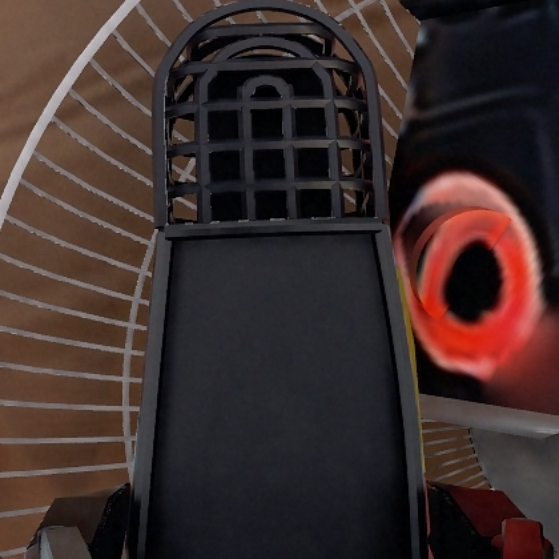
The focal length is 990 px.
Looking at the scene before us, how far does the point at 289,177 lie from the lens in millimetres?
226

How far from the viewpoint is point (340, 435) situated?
0.692 ft

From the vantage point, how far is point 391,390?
8.49 inches

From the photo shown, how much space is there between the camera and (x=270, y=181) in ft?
0.739

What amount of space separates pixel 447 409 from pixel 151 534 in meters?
0.087

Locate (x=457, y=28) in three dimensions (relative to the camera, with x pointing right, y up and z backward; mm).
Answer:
(41, 58, -231)

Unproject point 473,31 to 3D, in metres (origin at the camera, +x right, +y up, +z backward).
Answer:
(0.045, 0.057, -0.231)

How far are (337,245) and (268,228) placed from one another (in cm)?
1.6

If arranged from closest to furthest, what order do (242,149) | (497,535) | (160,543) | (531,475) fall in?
(497,535) → (160,543) → (242,149) → (531,475)

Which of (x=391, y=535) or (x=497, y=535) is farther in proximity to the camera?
(x=391, y=535)

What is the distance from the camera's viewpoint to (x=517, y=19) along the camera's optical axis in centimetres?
23.0

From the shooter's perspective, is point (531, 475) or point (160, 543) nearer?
point (160, 543)

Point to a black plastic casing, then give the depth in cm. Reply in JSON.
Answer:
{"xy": [329, 461], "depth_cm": 20.9}

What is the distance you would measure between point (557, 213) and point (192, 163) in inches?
4.83

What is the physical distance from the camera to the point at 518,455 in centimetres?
28.9

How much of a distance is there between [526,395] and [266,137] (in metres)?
0.083

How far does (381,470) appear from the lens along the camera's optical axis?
21.0 centimetres

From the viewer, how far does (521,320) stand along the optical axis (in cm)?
22.9
